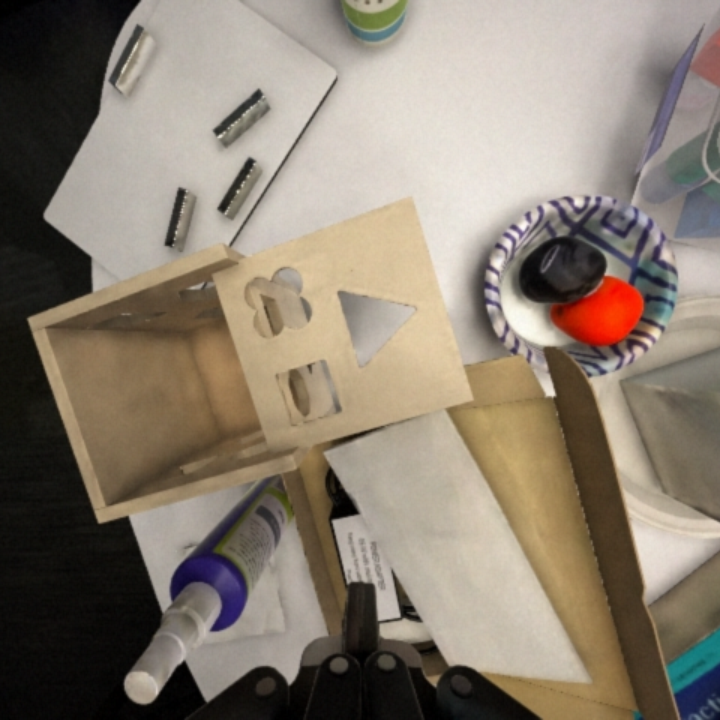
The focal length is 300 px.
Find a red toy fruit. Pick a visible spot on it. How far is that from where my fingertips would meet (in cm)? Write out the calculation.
Where the fingertips would meet: at (360, 608), depth ≈ 12.1 cm
Red toy fruit: at (602, 305), depth ≈ 23.4 cm
Forward = object depth - fingertip depth = 23.4 - 12.1 = 11.3 cm
Right of the fingertips ≈ 19.3 cm
Down from the fingertips ≈ -14.5 cm
Distance = √(forward² + right² + down²) = √(11.3² + 19.3² + (-14.5)²) = 26.7 cm
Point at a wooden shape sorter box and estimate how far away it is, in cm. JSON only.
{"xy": [213, 380], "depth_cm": 32.3}
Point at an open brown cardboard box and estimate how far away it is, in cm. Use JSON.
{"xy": [512, 392], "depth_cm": 21.8}
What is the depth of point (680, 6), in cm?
26.3
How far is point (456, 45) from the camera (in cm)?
28.4
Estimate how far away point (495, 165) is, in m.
0.29
